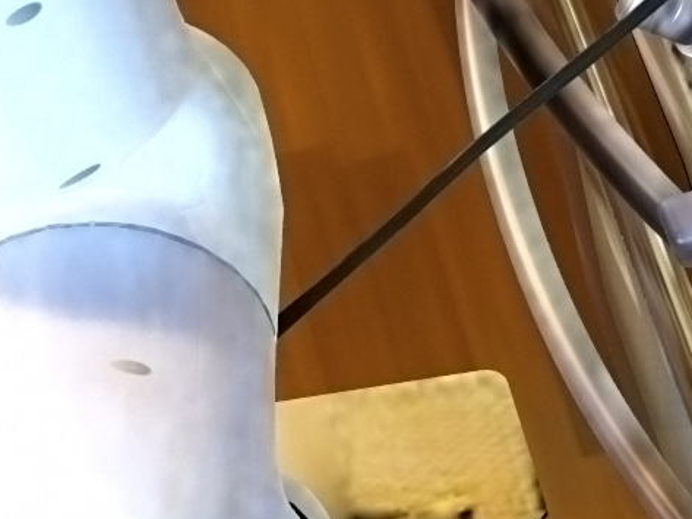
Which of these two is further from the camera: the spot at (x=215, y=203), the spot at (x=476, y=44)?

spot at (x=476, y=44)

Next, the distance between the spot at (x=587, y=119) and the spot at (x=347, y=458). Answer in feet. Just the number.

0.8

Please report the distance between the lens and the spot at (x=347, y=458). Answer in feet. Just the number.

5.2

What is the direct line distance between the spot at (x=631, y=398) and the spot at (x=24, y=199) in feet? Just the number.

5.2

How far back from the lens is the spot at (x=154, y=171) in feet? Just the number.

3.6

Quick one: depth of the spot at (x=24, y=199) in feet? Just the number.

3.4

